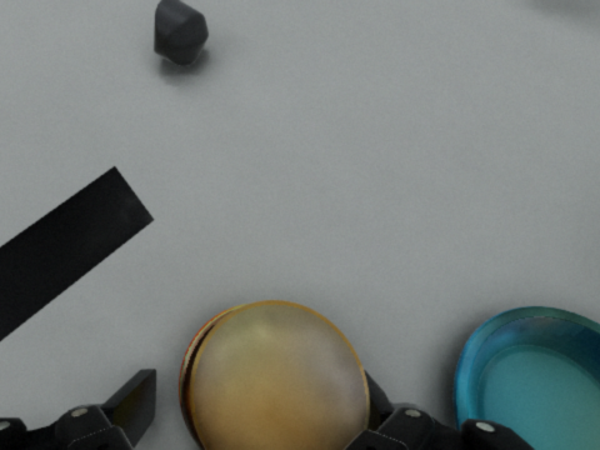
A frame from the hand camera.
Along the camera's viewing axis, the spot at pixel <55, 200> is 7 inches out.
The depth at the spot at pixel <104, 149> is 7 inches.
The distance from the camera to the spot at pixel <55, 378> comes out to 5 inches.
